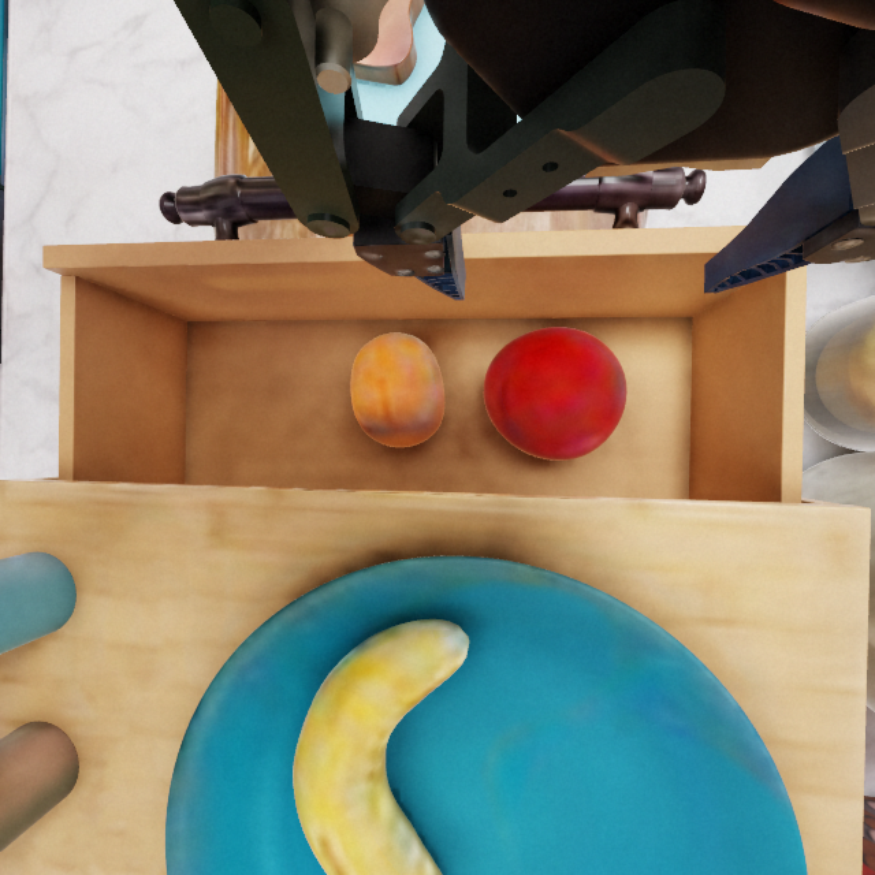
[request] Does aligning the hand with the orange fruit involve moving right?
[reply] Nope
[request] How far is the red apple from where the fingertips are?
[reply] Approximately 7.5 cm
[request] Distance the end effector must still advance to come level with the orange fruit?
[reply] Approximately 6.9 cm
